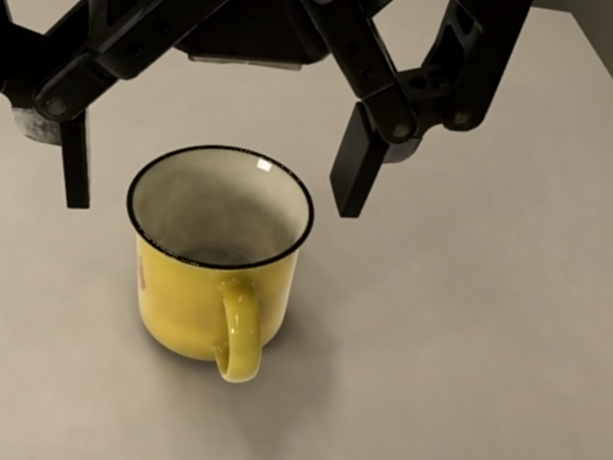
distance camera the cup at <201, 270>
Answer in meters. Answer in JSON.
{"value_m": 0.322}
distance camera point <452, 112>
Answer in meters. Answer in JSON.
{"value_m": 0.208}
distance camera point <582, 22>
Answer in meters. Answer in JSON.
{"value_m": 1.670}
